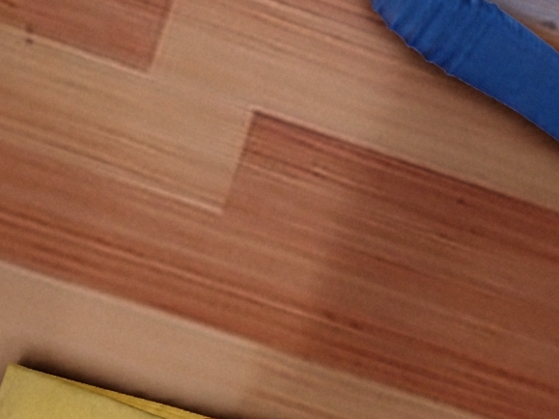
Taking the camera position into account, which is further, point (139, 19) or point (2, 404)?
point (139, 19)

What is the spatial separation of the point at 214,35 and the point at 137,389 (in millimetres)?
99

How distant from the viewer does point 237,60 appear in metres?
0.24

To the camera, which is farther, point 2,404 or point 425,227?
point 425,227

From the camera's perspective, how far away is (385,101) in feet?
0.81

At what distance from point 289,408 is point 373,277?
0.04m

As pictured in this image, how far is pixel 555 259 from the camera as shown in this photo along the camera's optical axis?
0.815ft

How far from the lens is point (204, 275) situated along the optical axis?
0.23 meters

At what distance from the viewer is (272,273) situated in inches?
9.36

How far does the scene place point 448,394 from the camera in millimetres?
241

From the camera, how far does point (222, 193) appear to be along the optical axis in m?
0.24

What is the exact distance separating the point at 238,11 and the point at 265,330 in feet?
0.29

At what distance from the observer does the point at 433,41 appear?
235mm

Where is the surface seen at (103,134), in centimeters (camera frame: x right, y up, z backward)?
(-4.8, 2.0, -23.5)

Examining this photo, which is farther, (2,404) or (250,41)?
(250,41)

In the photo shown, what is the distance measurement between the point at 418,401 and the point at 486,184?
0.06 meters

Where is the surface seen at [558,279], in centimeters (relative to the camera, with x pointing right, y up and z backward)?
(7.7, -1.9, -24.8)
